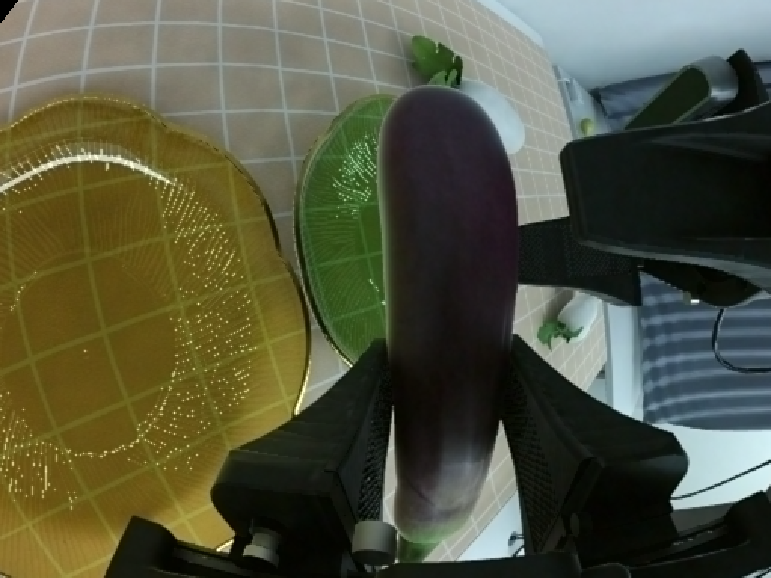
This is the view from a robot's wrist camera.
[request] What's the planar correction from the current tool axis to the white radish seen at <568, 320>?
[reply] right 200 mm, down 179 mm
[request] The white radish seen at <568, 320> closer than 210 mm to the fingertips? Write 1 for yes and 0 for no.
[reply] 0
